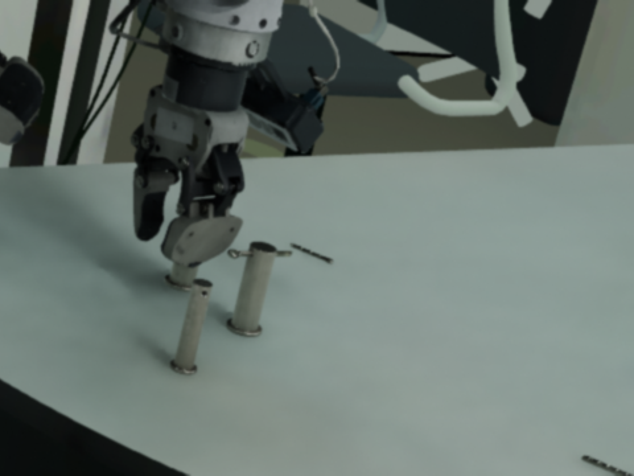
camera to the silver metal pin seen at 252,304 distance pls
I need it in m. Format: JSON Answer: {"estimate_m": 1.26}
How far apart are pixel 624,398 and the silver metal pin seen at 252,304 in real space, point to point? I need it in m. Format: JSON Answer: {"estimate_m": 0.29}
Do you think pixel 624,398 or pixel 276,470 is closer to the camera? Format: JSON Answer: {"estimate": "pixel 276,470"}
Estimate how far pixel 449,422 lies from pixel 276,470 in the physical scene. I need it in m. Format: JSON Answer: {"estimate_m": 0.17}
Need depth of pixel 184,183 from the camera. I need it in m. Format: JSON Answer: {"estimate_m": 1.24}
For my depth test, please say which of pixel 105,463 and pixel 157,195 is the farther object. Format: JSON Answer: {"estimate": "pixel 157,195"}
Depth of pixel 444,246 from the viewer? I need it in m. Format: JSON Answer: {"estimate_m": 1.55}
